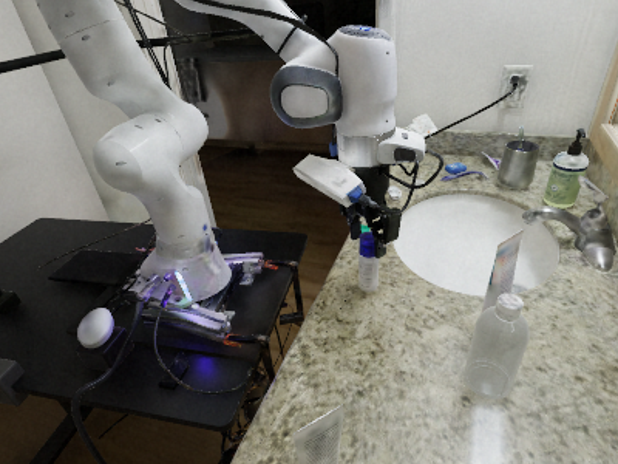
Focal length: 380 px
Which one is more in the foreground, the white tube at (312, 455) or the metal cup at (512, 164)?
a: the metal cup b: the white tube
b: the white tube

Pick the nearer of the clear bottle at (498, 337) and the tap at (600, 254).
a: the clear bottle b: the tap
a: the clear bottle

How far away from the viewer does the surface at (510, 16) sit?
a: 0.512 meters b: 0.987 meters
b: 0.987 meters

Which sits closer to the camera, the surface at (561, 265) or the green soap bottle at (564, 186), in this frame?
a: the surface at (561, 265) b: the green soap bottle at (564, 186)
a: the surface at (561, 265)

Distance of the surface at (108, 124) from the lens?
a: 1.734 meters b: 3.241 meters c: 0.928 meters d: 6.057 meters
a: 1.734 meters

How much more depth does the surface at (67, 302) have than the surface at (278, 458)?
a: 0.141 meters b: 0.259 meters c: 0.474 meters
c: 0.474 meters

